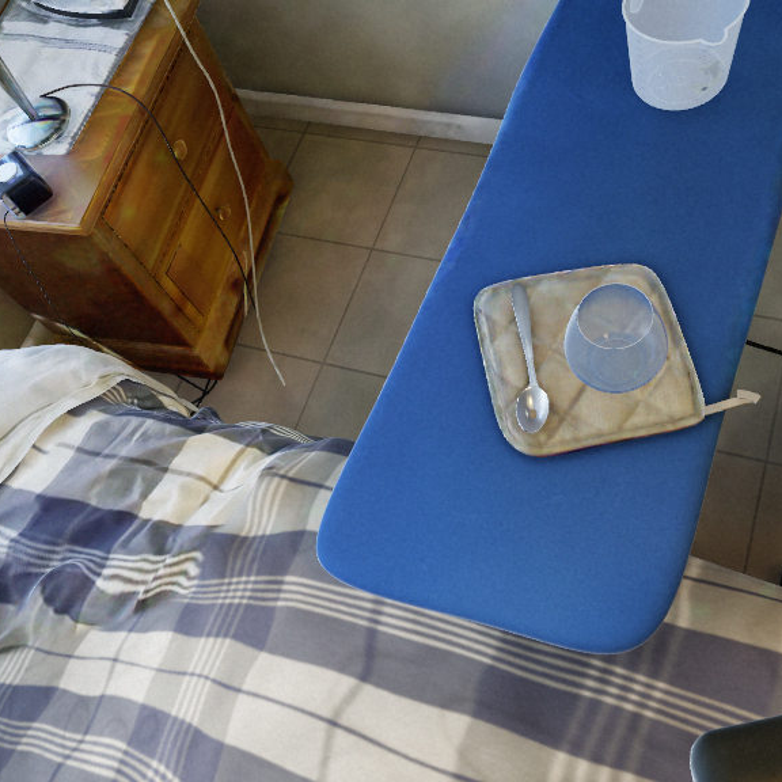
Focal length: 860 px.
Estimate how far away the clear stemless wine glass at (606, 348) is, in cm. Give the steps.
True size ≈ 10.2 cm
Edge pixels: (578, 377), (652, 302)
Size in pixels = √((652 - 578)² + (377 - 302)²) = 105 px
Distance from the camera = focal length · true size / size in pixels = 860 · 10.2 / 105 = 83.5 cm
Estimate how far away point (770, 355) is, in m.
1.818
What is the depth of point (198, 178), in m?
1.881
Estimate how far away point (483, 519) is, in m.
0.861
